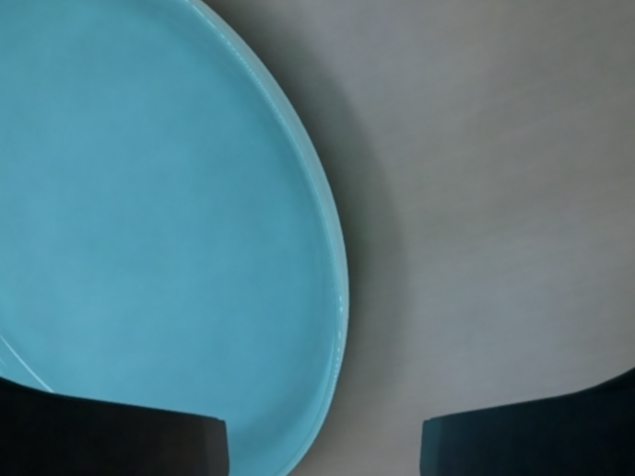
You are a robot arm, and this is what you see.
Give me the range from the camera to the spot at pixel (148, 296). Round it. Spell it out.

Nineteen centimetres

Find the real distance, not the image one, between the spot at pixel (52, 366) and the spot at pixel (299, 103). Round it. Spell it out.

Fifteen centimetres

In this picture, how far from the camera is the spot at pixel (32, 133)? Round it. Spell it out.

Eighteen centimetres

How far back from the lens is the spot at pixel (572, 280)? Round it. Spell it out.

Thirteen centimetres

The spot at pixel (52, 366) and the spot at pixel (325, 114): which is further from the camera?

The spot at pixel (52, 366)

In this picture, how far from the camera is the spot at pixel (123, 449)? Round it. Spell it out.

Six centimetres

